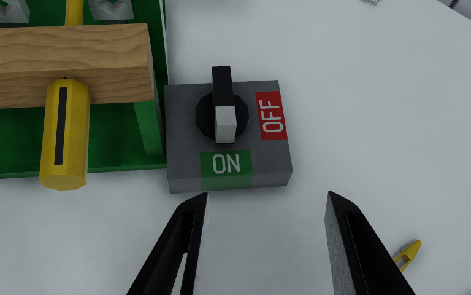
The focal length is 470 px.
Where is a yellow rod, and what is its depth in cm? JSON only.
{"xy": [67, 169], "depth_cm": 17.4}
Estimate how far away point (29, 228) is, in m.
0.257
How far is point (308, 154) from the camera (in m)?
0.287
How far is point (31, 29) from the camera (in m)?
0.193
